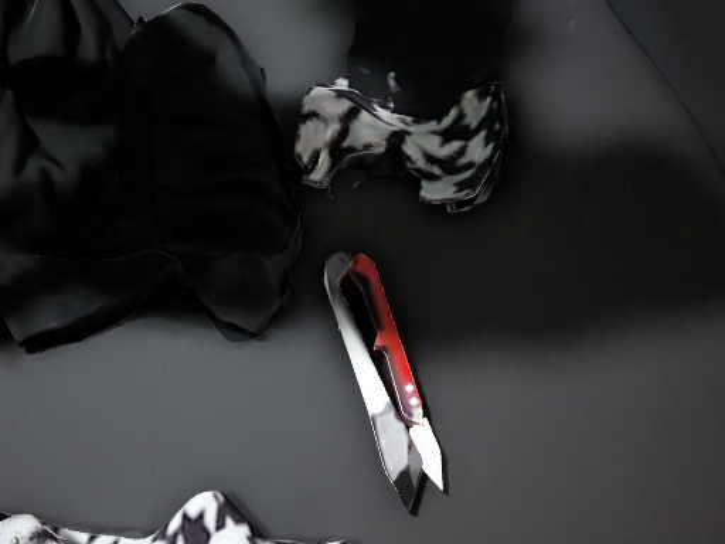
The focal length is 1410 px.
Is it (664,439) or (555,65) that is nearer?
(664,439)

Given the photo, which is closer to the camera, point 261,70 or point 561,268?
point 561,268

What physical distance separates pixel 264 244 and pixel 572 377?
0.127 m

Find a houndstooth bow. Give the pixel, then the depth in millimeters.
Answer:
(351, 142), 565 millimeters

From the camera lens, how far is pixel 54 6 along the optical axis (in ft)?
1.917

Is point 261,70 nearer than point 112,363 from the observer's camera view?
No

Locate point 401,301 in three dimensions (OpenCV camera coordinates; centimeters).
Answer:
(1.5, 1.1, 54.1)

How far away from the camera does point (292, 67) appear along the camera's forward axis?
588 millimetres

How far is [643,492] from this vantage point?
1.667ft

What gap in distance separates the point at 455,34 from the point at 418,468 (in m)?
0.192

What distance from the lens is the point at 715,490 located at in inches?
20.02

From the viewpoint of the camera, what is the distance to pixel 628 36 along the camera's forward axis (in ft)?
1.958

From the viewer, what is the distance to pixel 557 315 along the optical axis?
1.768 ft

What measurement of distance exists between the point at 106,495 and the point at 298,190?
0.465 feet

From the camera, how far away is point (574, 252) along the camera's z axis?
1.807 ft

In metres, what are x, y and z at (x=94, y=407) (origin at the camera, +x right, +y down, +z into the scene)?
(-0.099, 0.050, 0.520)

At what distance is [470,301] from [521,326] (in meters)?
0.022

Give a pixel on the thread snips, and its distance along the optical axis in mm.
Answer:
[395,444], 508 mm

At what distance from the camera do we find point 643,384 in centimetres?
52.7
